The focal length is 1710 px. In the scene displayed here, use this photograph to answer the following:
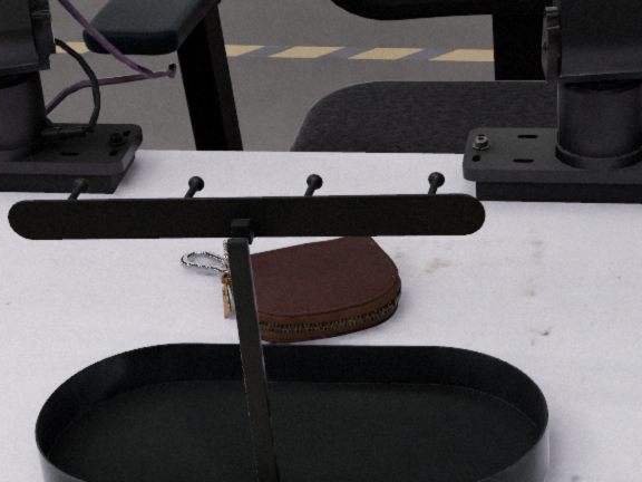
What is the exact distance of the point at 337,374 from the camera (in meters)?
1.054

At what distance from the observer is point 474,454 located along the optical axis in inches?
38.58

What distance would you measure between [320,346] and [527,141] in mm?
311

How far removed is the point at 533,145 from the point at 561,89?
6.2 centimetres

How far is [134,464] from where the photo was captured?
997 millimetres

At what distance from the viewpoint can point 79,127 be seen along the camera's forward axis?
4.318 feet

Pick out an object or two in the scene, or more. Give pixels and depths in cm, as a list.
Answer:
- black stand [485,411]: 101.8 cm

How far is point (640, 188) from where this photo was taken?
4.038 feet

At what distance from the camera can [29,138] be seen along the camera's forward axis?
131.7cm

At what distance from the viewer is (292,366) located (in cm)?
105.6

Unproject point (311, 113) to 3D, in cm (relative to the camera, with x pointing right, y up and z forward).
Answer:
(-1.1, 14.2, 189.5)

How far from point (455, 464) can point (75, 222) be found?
10.29 inches

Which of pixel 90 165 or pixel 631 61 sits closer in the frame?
pixel 631 61

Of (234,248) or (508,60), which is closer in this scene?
(234,248)

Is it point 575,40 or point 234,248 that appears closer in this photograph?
point 234,248

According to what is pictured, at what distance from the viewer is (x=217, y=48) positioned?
1627 mm

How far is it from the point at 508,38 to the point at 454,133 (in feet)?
0.658

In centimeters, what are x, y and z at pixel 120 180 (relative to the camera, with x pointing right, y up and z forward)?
(-15.6, 4.7, 133.2)
